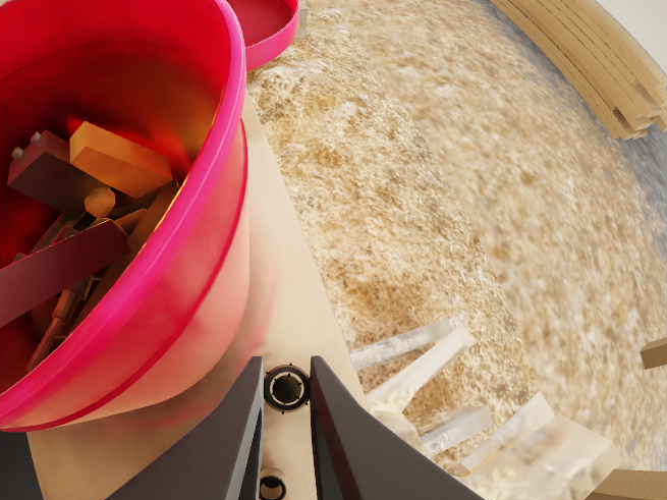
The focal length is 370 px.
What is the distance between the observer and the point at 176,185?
0.14 meters

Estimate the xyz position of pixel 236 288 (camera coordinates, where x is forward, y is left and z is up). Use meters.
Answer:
(0.089, 0.024, -0.010)

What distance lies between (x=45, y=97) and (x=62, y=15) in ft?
0.11

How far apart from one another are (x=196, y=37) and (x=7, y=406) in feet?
0.27

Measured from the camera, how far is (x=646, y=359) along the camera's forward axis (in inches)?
35.07

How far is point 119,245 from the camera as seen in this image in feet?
0.33

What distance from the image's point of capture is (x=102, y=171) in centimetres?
10.5

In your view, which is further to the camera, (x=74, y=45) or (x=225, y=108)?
(x=74, y=45)

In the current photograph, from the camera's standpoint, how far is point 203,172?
4.0 cm

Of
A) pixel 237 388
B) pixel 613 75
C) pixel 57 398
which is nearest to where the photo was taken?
pixel 57 398

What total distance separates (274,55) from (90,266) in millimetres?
153

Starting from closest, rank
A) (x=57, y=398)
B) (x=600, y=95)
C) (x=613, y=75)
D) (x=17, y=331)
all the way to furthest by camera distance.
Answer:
(x=57, y=398), (x=17, y=331), (x=613, y=75), (x=600, y=95)

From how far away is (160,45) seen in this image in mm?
85

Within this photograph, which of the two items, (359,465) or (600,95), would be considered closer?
(359,465)

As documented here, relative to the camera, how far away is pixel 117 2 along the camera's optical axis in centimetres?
7.1

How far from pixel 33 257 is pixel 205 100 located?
63mm

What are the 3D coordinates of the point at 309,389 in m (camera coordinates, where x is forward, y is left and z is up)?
(0.106, 0.007, -0.042)

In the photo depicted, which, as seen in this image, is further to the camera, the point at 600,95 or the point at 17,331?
the point at 600,95

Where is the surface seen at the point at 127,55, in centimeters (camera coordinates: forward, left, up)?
(9.0, 6.2, 6.1)

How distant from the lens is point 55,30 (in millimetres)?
74

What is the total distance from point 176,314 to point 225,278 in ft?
0.06

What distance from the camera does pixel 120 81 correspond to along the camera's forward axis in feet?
0.33

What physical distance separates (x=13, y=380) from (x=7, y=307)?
0.158 feet
